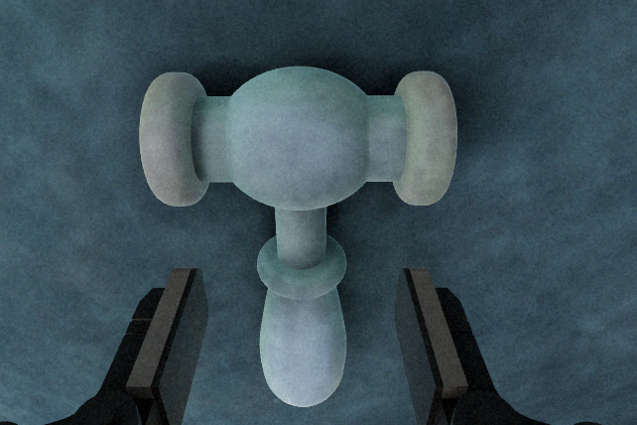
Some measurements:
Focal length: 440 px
What side-to-side motion aligns the claw with the spot at pixel (621, 271)? No need to be exact.
right: 0.12 m

how far do I still have to push forward to be even with the spot at pixel (621, 271)
No need to be exact.
0.03 m

